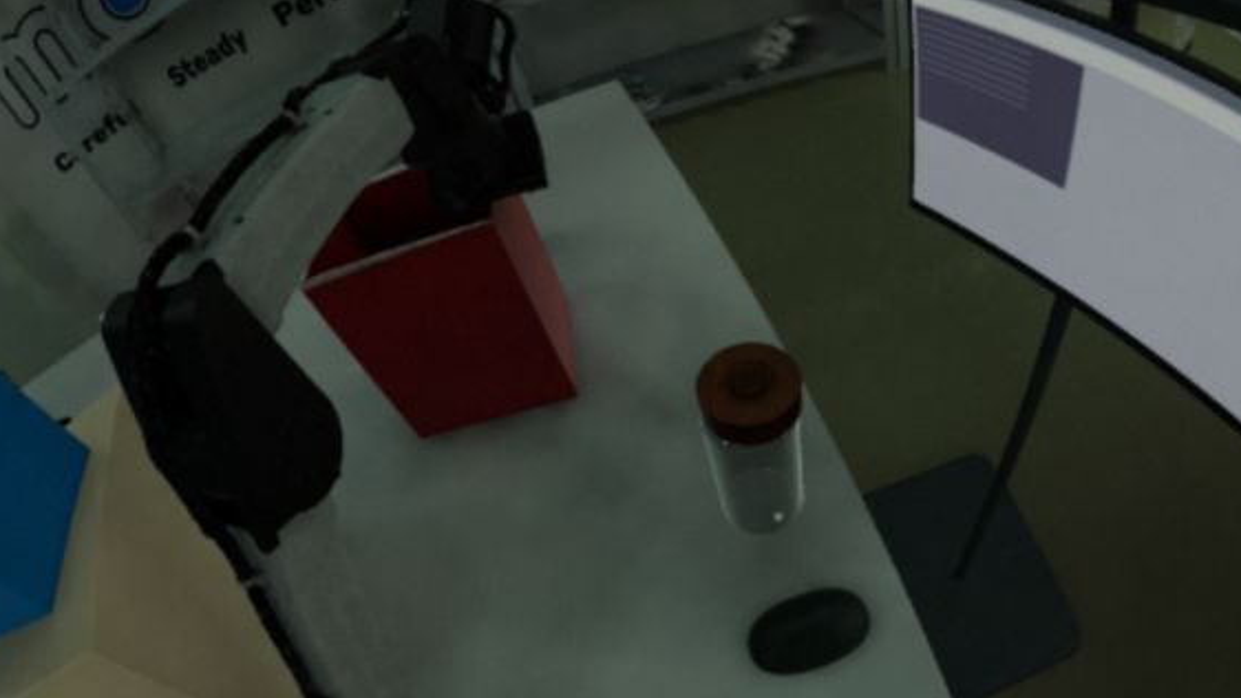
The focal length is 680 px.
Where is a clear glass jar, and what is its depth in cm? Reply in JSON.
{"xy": [773, 467], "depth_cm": 51.8}
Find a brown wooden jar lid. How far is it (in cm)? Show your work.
Position in the image: (754, 385)
Endpoints: (695, 394), (801, 394)
Size in pixels = 801 - 695 = 106 px
True size ~ 7.8 cm
Depth = focal length * true size / size in pixels = 680 * 7.8 / 106 = 50.0 cm
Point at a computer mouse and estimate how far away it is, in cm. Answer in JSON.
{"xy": [789, 643], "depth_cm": 52.2}
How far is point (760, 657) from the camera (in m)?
0.54
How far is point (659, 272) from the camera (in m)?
0.85
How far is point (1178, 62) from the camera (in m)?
0.28
